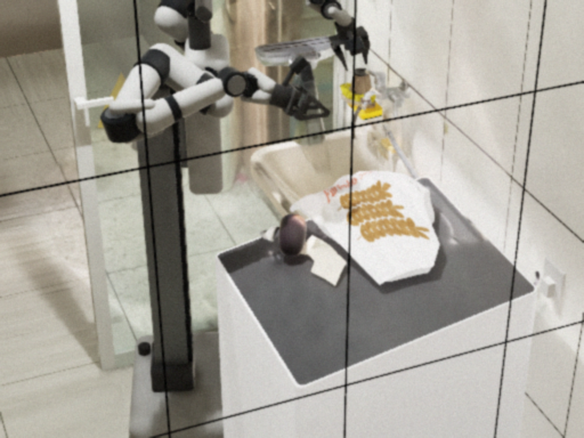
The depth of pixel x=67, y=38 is 3.4m.
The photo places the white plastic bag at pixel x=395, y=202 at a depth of 3.0m.
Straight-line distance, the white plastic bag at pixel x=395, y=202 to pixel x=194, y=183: 0.6m.
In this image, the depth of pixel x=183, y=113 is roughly 2.8m.
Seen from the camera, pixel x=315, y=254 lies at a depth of 3.0m.
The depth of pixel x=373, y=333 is 2.7m.
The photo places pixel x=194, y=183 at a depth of 3.2m.
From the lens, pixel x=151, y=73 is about 2.9m away.
